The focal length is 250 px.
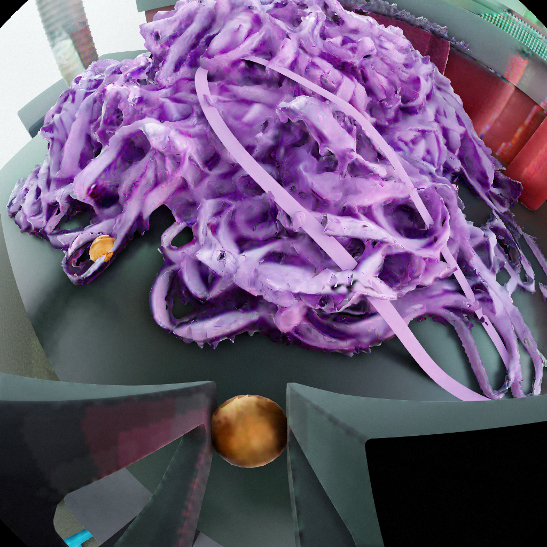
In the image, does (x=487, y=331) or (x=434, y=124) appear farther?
(x=434, y=124)

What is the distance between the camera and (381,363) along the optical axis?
12.2cm

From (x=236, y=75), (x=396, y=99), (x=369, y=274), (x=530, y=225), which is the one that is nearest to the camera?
(x=369, y=274)

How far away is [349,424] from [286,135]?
0.161 meters

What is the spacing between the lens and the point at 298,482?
4.1cm

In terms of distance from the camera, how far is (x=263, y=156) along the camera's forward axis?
157 millimetres

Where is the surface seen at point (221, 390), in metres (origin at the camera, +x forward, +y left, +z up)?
(0.115, 0.026, -0.058)

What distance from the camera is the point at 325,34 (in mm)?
133

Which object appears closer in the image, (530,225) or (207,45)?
(207,45)

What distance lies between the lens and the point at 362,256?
0.370ft

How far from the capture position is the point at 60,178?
0.159 meters

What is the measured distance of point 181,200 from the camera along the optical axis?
0.150 m

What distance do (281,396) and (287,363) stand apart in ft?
0.056

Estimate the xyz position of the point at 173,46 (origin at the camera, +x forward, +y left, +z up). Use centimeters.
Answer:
(12.7, 7.6, 17.4)

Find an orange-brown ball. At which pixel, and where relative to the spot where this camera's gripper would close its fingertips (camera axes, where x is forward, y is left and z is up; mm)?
(239, 434), offset (-14, 2, -2)

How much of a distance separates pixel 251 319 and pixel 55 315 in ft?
0.454

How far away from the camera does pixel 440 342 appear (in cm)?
12.6

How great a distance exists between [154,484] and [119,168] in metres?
0.195
